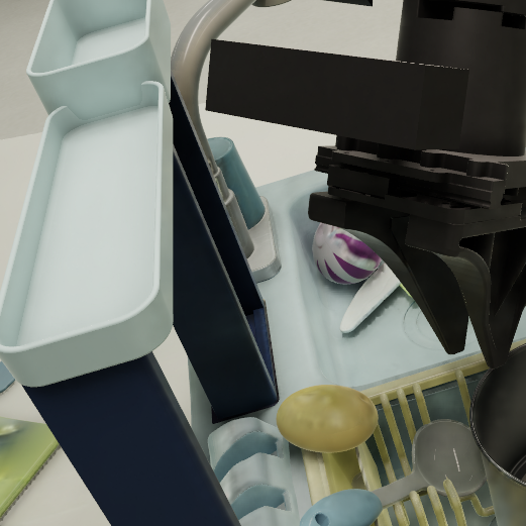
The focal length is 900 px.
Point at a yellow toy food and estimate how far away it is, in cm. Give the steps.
Location: (344, 416)
Edge pixels: (275, 418), (377, 418)
Span in pixels = 377 − 275 = 102 px
Actual span ≈ 4.9 cm
Depth = focal length × actual span / span in pixels = 900 × 4.9 / 102 = 43.2 cm
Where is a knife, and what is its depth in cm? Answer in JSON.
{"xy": [362, 302], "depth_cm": 61.0}
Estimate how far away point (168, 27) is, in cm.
43.6
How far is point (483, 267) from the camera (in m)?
0.344
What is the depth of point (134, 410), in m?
0.259
